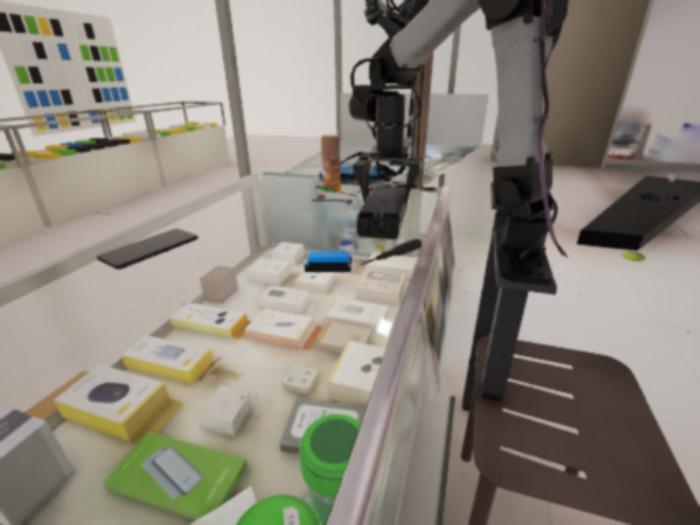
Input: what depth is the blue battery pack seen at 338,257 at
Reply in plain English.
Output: Estimated at 0.614 metres.
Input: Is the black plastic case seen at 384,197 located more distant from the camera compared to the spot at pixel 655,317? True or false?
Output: false
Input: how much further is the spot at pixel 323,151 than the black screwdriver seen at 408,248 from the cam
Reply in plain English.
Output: That's about 0.333 metres.
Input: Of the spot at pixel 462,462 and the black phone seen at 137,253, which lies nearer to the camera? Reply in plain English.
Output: The black phone seen at 137,253 is nearer the lens.
